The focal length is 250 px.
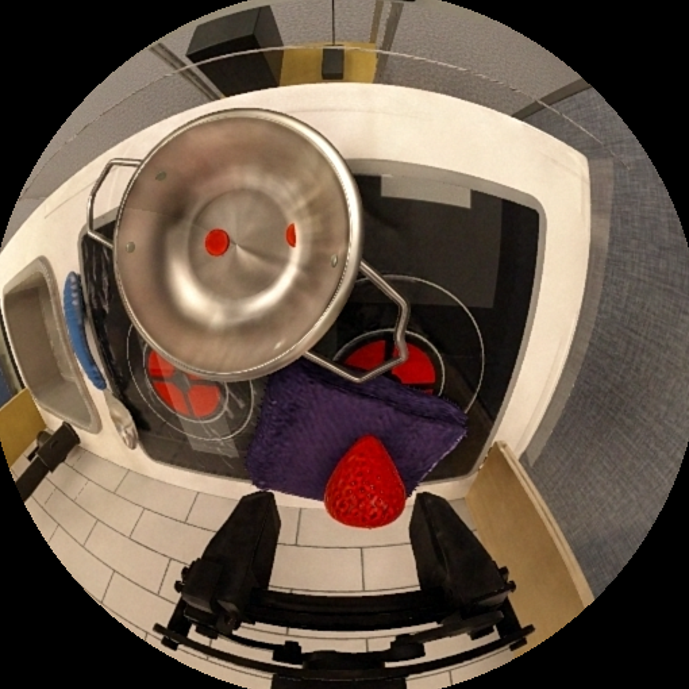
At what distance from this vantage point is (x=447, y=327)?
0.11 m

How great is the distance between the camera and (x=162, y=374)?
0.384 ft

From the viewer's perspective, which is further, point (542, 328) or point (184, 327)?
point (542, 328)

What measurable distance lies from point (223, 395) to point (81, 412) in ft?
0.78

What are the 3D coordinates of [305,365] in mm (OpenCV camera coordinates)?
(-17, 9, 105)

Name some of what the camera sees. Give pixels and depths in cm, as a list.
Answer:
- blue handled spoon (72, 300): 8.6 cm
- strawberry (378, 482): 9.4 cm
- silver metal bowl (227, 322): 9.8 cm

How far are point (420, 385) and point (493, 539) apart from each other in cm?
14.0

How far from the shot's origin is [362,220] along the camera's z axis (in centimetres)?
6.5

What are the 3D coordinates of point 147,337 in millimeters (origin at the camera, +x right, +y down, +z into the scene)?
(-79, -3, 77)

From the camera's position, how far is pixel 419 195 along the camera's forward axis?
0.278 ft

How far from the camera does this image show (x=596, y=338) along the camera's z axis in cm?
14.2

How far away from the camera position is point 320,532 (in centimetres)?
15.2

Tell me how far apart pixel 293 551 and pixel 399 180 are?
0.768ft

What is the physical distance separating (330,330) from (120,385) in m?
0.16

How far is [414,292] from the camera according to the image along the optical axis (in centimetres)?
10.1

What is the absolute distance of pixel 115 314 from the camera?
0.10 metres

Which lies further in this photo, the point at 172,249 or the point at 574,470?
the point at 574,470

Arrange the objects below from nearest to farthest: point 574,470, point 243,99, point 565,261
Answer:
point 243,99 → point 565,261 → point 574,470
